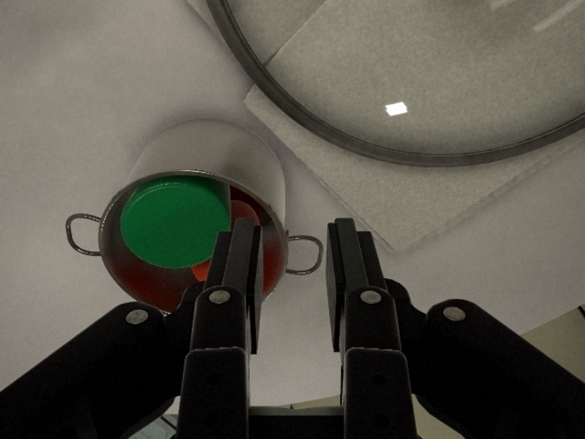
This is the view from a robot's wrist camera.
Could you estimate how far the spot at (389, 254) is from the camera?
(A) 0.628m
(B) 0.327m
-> (B) 0.327m
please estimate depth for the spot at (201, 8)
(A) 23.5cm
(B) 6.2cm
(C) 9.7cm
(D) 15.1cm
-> (A) 23.5cm
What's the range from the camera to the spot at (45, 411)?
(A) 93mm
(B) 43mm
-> (A) 93mm
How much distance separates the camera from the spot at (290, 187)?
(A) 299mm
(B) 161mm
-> (A) 299mm
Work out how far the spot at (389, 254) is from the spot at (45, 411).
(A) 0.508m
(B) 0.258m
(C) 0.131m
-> (B) 0.258m
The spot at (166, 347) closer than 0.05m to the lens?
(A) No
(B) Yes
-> (A) No
